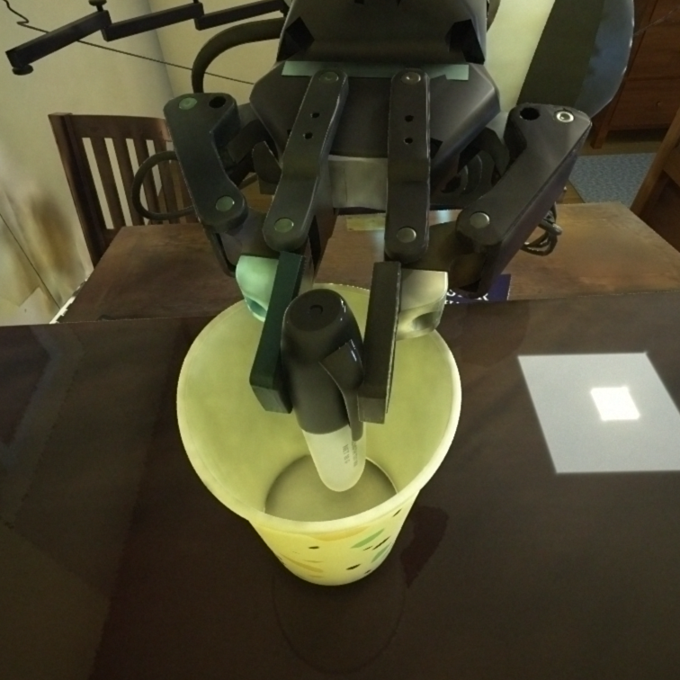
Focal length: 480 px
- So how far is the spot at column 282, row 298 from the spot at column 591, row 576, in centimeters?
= 18.8
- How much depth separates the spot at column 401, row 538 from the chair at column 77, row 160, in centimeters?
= 88.6
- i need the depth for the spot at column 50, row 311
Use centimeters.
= 144.2
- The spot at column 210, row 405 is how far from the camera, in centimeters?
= 16.6
